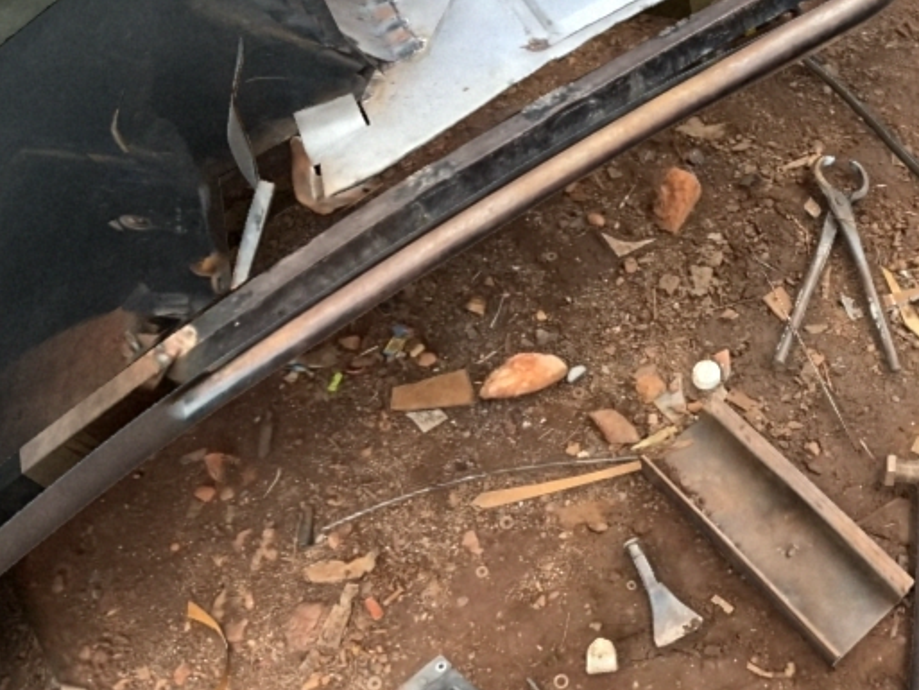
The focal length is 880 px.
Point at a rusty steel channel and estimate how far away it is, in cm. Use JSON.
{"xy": [722, 477], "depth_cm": 99.7}
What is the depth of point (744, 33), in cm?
64.0
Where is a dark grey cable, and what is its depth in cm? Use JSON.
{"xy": [837, 90], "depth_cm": 125.7}
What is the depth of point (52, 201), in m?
0.901
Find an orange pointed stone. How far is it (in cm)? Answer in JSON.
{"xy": [547, 371], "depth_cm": 110.5}
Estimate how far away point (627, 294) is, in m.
1.167
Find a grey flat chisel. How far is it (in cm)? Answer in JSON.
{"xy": [672, 619], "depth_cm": 92.9}
